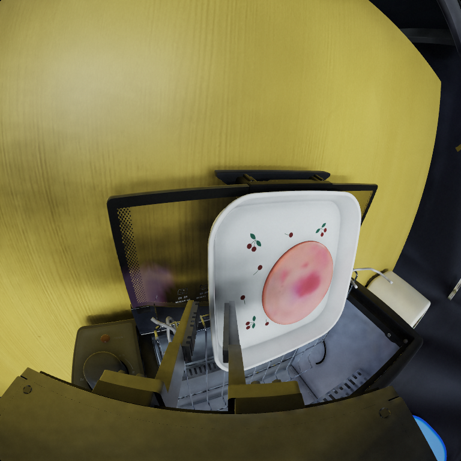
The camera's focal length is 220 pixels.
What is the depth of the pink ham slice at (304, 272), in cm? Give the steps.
True size ≈ 8.1 cm
Edges: (272, 321), (323, 244)
Size in the image = √((323 - 272)² + (321 - 244)²) = 92 px
Distance = focal length · true size / size in the image = 220 · 8.1 / 92 = 19.4 cm
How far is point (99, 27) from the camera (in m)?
0.093
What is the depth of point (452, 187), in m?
0.610
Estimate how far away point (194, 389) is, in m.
0.297
